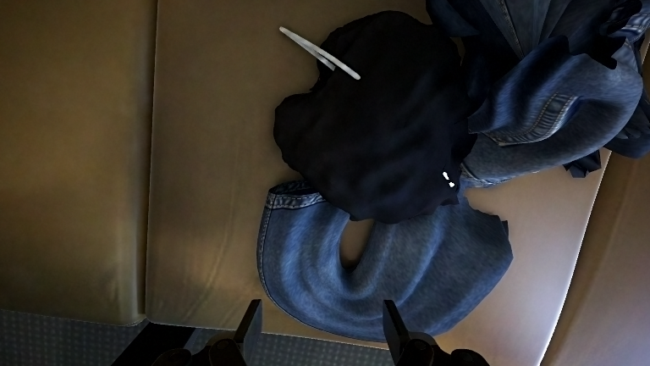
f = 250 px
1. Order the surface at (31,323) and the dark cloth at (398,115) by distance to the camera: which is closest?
The dark cloth at (398,115).
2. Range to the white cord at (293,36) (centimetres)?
Approximately 24.2 cm.
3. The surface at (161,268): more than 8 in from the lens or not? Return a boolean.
True
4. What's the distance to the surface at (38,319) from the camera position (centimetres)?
Approximately 82.6 cm.
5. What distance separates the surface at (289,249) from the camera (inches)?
Approximately 9.9 in.
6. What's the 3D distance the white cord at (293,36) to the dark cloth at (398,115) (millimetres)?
Approximately 133 mm.
